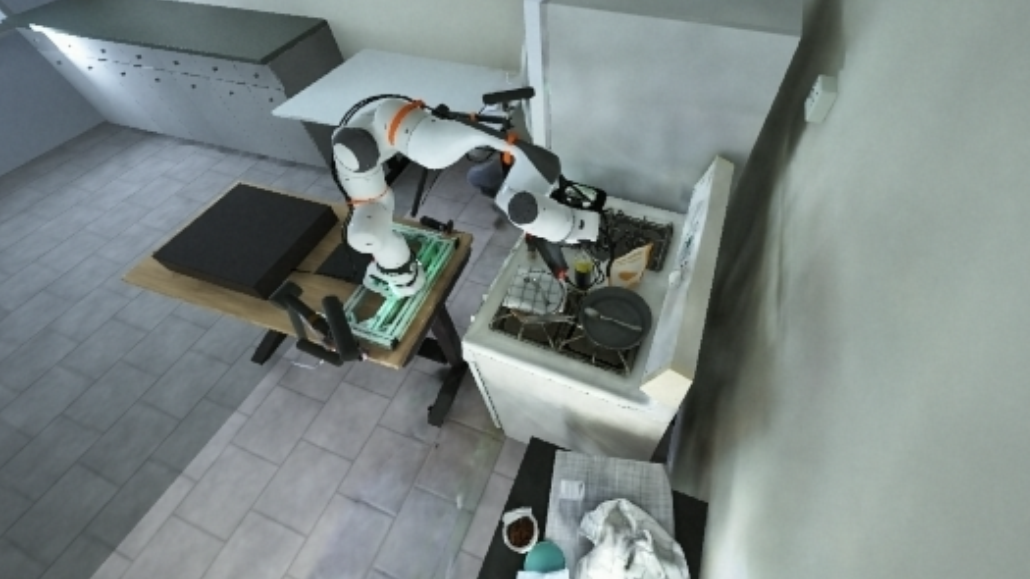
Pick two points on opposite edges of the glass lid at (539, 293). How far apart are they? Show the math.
Real size ≈ 14.7 cm
Edges: (515, 293), (565, 293)
Size in pixels = 565 - 515 = 50 px
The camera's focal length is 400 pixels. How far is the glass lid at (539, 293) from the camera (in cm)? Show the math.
Distance = focal length × real size / size in pixels = 400 × 14.7 / 50 = 117.6 cm
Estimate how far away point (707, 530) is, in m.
1.03
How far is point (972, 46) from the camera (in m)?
0.51
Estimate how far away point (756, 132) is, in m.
1.19
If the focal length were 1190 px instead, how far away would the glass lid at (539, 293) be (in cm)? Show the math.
Distance = focal length × real size / size in pixels = 1190 × 14.7 / 50 = 349.9 cm
